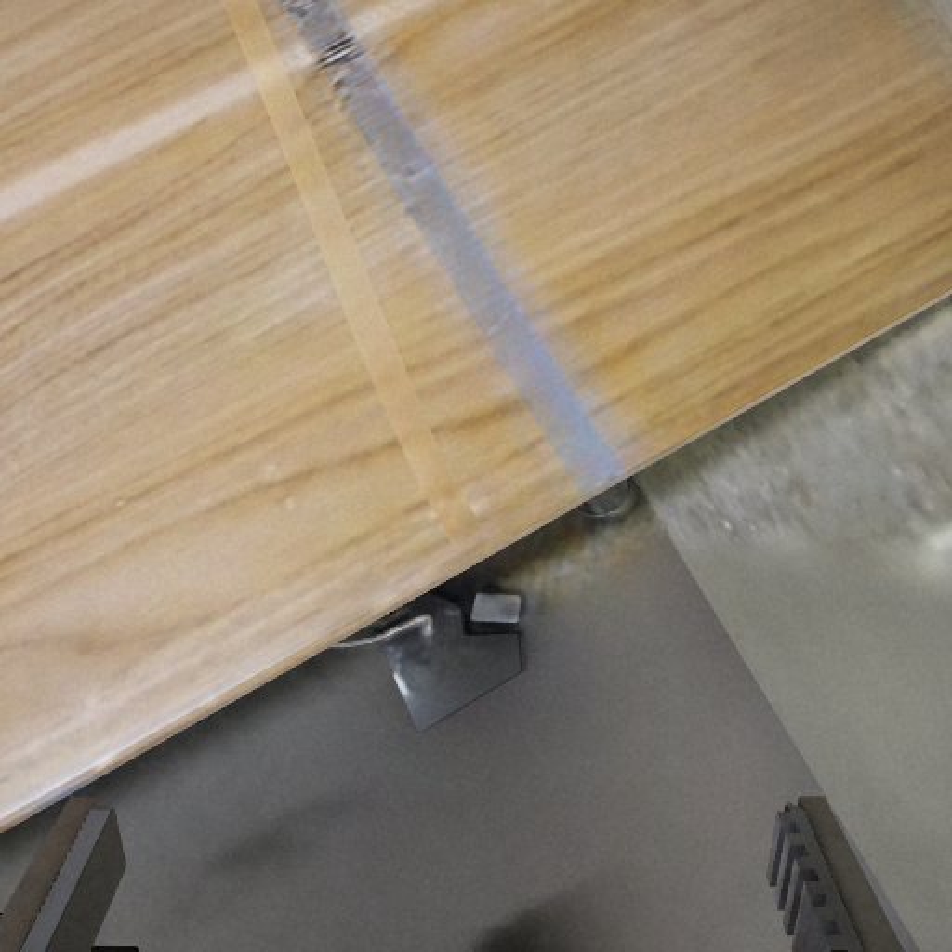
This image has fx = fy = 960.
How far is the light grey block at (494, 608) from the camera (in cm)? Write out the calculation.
Actual size: about 6.0 cm
Opposite edges: (472, 608), (520, 608)
Apparent size = 520 - 472 = 48 px
Depth = focal length * actual size / apparent size = 960 * 6.0 / 48 = 120.0 cm
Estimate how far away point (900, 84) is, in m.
0.401
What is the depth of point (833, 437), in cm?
68.3
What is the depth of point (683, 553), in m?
1.214
